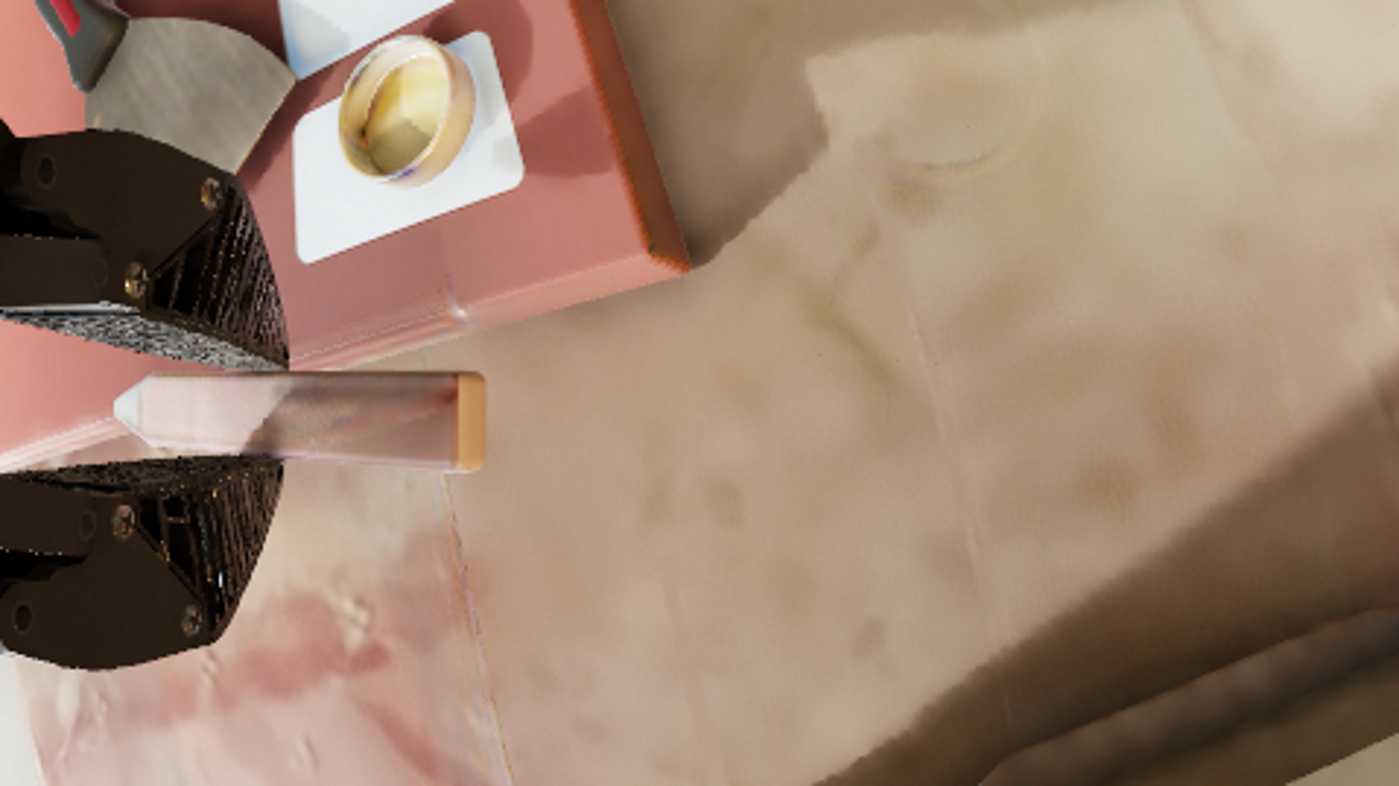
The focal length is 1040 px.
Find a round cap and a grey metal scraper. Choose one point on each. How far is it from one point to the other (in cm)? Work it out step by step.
Round cap: pixel (395, 94), depth ≈ 25.7 cm
Grey metal scraper: pixel (127, 83), depth ≈ 30.8 cm
Difference in the image plane ≈ 11.1 cm
Depth difference = 30.8 - 25.7 = 5.1 cm
Distance = √(difference in the image plane² + depth difference²) = √(11.1² + 5.1²) = 12.2 cm
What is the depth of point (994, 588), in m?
0.207
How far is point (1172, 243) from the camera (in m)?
0.193
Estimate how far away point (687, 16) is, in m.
0.248
